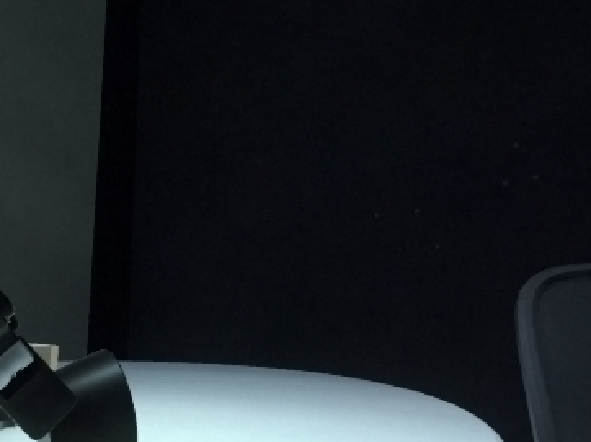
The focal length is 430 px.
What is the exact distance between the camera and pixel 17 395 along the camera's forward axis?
0.444 ft

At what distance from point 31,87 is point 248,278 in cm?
93.3

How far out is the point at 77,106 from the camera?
1386mm

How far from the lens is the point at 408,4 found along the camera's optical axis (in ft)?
3.915

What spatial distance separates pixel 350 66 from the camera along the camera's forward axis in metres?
1.241

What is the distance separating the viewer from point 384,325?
3.445 ft

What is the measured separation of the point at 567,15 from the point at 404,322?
69.2 centimetres

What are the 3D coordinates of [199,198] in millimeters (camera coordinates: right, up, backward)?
(-355, 74, -1430)

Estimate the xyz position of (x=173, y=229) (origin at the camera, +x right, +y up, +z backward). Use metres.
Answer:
(-0.462, -0.033, -1.466)

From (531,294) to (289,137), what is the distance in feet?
3.048

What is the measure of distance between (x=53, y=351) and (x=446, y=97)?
3.248 feet

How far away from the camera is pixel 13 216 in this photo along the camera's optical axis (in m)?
1.118

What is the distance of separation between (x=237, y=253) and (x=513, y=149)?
72.5cm

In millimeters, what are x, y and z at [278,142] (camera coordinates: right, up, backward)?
(-82, 228, -1310)

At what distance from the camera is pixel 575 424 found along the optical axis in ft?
1.224

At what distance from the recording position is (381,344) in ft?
3.424

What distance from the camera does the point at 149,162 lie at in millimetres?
1608
